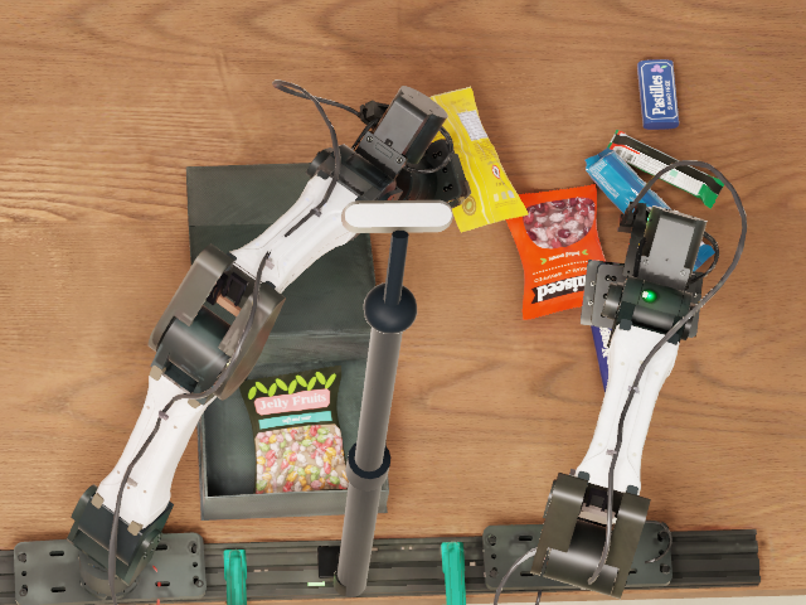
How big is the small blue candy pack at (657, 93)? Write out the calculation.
Real size ≈ 8.3 cm
Opposite edges: (654, 59), (661, 129)
Size in the image = √((661 − 654)² + (129 − 59)²) = 70 px
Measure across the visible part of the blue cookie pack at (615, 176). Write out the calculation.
Real size ≈ 4.0 cm
Opposite edges: (602, 189), (628, 165)
Size in the image = √((628 − 602)² + (189 − 165)²) = 35 px
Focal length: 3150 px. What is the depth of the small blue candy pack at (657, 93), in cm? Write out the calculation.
Distance from the camera = focal length × real size ÷ size in the image = 3150 × 8.3 ÷ 70 = 373.5 cm
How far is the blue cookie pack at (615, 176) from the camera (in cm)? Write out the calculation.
Distance from the camera = focal length × real size ÷ size in the image = 3150 × 4.0 ÷ 35 = 360.0 cm
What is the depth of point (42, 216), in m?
3.518
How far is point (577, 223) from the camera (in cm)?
353.9
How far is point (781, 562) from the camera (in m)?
3.429
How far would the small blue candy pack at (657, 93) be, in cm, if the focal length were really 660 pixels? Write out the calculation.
Distance from the camera = focal length × real size ÷ size in the image = 660 × 8.3 ÷ 70 = 78.3 cm
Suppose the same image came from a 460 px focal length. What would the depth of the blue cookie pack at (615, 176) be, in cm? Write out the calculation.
Distance from the camera = focal length × real size ÷ size in the image = 460 × 4.0 ÷ 35 = 52.6 cm
